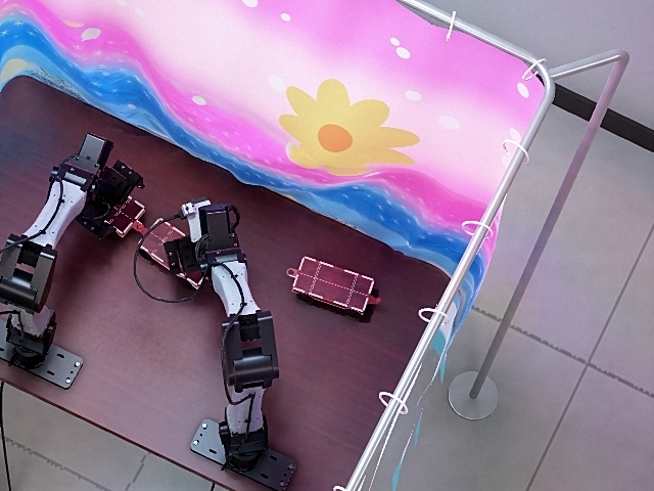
(1) What is the distance between the camera and the red toy carriage at x=329, y=283? Round it. Reply in plain English.
Solution: 4.5 m from the camera.
(2) Which lies at the greater depth: the spot at pixel x=347, y=273 or the spot at pixel x=540, y=301? Reply in plain English.
Solution: I think the spot at pixel x=540, y=301.
(3) Please report the distance between the lens and the spot at pixel x=644, y=261. Round it. Reply in plain English.
Solution: Maybe 5.5 m.
(4) Is the spot at pixel x=264, y=296 less than 2 m from the camera? (yes/no)
Solution: no
(5) Which one is farther, camera-wise: the spot at pixel x=314, y=476 or the spot at pixel x=638, y=170? Reply in plain English.
Solution: The spot at pixel x=638, y=170 is more distant.
